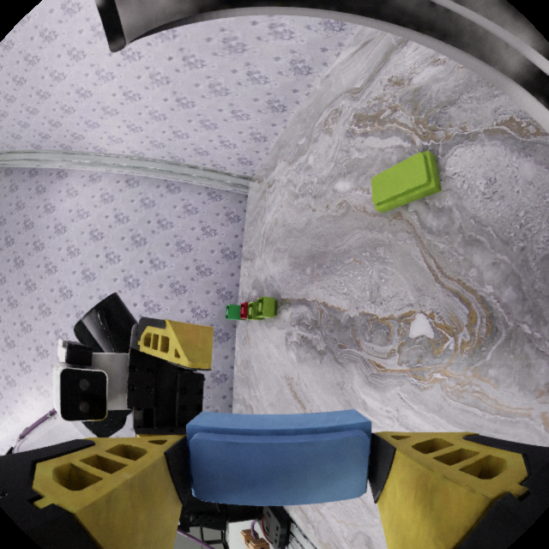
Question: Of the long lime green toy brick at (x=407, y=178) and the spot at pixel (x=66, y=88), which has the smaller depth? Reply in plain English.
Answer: Should be the long lime green toy brick at (x=407, y=178).

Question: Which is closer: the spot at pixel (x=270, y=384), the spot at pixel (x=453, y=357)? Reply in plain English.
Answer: The spot at pixel (x=453, y=357) is in front.

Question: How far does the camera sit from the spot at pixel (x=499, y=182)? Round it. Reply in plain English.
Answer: I'd say 10cm.

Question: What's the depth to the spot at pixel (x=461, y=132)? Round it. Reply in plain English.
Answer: Depth: 12cm.

